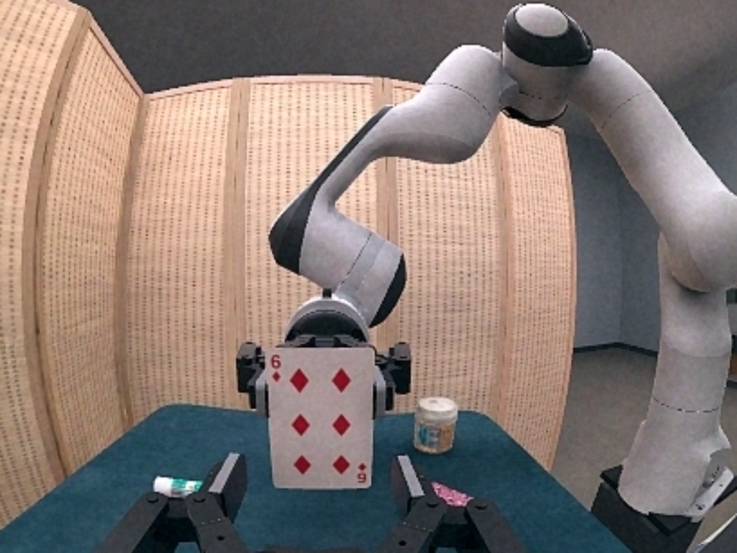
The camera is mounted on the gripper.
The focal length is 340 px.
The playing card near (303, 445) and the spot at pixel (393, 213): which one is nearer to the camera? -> the playing card near (303, 445)
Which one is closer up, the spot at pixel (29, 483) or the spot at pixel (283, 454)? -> the spot at pixel (283, 454)
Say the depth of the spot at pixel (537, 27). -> ~11.5 in
